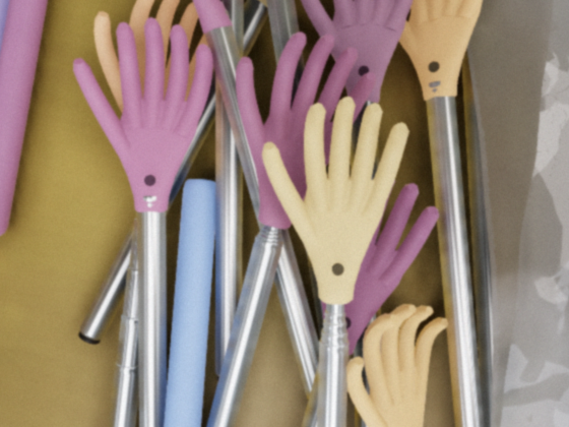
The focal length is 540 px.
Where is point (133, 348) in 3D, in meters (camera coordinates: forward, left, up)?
(0.192, 0.054, -0.048)

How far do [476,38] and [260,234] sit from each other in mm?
101

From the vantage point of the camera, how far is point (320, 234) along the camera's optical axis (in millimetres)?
168

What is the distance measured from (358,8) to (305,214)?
0.08m

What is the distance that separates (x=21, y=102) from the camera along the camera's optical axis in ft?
0.67

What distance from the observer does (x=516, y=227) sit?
0.600 feet

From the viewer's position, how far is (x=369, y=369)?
18.4cm

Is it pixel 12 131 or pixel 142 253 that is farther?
pixel 12 131

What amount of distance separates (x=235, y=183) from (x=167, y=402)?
8.1cm

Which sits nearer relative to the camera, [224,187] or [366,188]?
[366,188]

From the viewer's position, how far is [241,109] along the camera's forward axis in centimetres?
17.3

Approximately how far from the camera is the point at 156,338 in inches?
7.30

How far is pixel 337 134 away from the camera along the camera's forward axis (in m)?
0.17

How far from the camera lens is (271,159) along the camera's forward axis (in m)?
0.16

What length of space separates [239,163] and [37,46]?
9.3cm

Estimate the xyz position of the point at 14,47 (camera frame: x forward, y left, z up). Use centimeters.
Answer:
(20.0, 10.1, 6.2)
